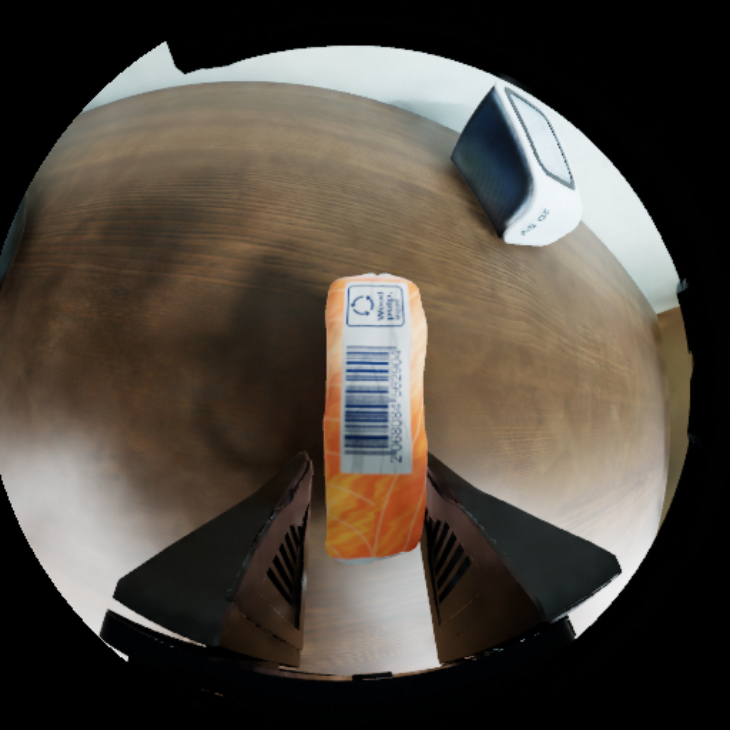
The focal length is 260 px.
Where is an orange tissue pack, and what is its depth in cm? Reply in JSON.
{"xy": [385, 328], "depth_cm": 6.2}
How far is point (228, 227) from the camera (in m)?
0.106
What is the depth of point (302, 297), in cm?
11.1
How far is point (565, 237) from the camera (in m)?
0.218
